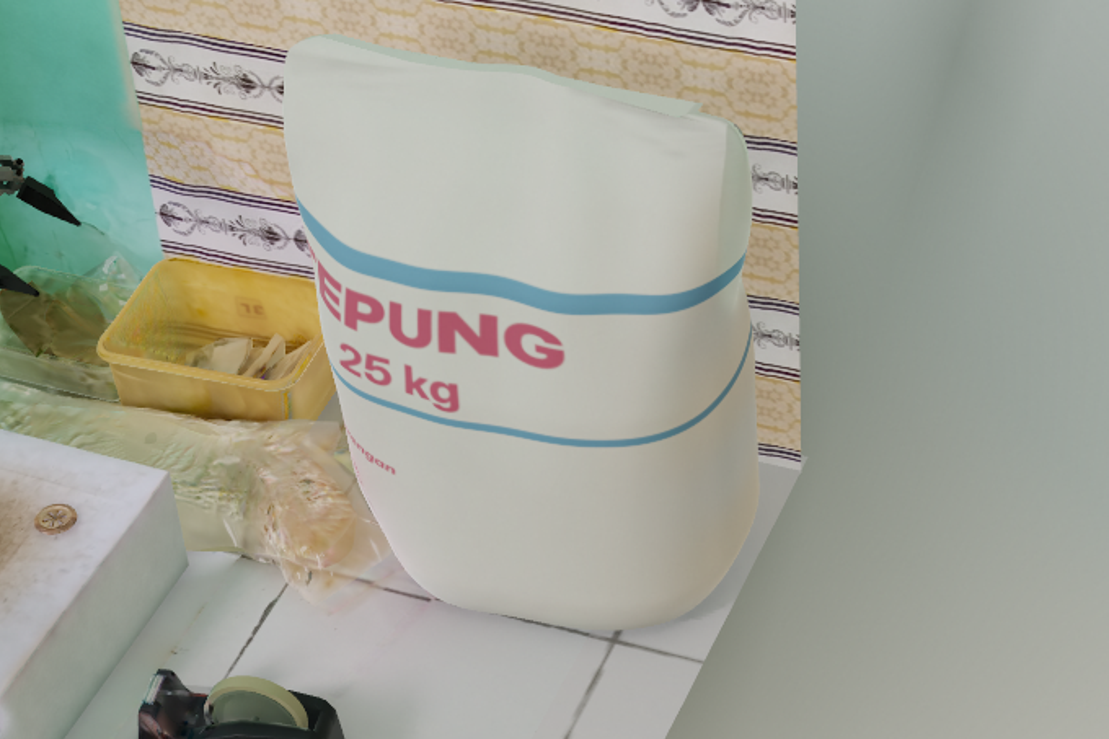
The white printed sack: how wide?
Answer:
The breadth of the white printed sack is about 0.35 m.
